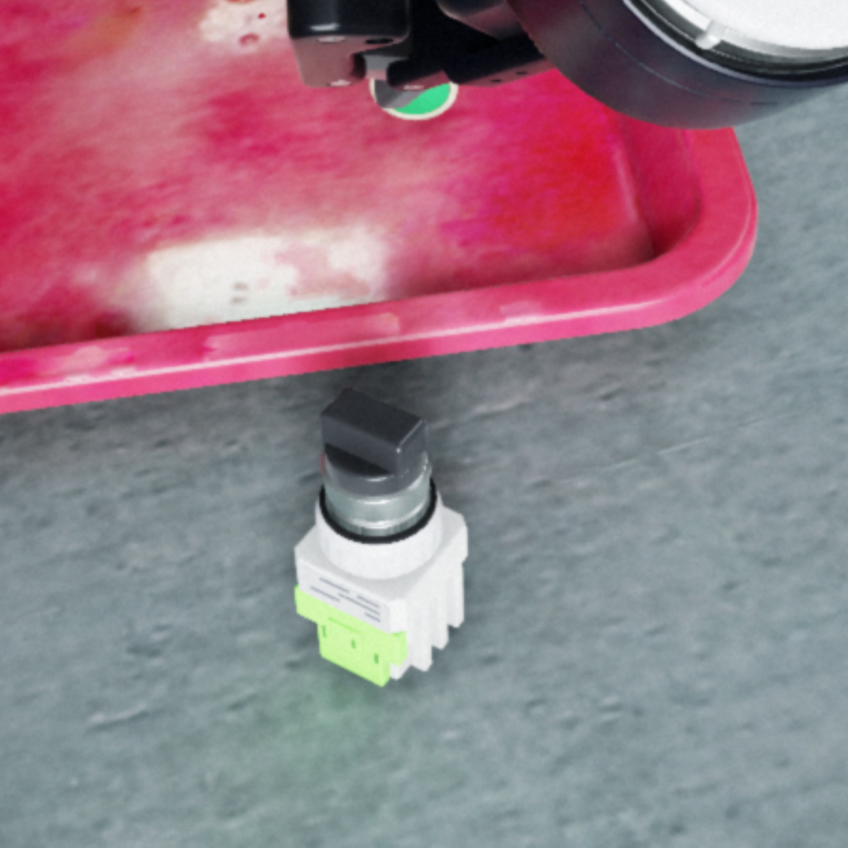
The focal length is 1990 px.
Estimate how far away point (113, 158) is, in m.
0.594
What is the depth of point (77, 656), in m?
0.479
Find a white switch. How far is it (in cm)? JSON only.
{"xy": [375, 459], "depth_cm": 42.3}
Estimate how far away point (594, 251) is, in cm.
54.5
